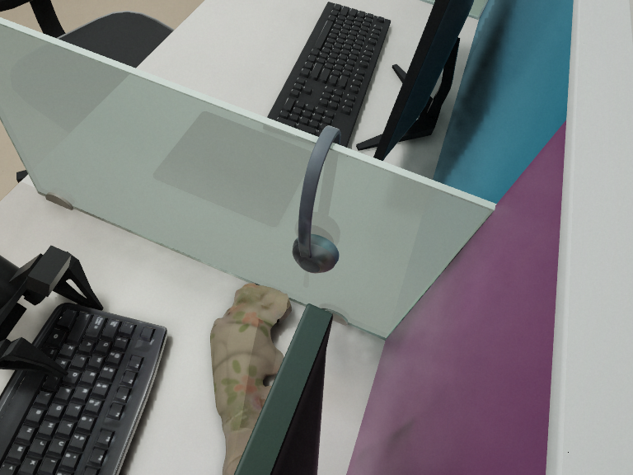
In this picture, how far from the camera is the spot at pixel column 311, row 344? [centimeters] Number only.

21.0

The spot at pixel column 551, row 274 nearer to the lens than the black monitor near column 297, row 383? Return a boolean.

False

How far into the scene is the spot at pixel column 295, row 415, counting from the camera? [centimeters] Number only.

19.3

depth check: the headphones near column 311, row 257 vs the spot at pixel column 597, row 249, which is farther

headphones near column 311, row 257

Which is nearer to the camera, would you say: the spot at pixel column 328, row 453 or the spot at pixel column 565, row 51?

spot at pixel column 565, row 51

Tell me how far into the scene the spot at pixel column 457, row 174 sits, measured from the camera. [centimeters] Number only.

62.5

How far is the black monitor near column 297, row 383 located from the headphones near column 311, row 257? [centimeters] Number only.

29.0

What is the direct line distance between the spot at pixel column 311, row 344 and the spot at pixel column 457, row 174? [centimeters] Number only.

47.4

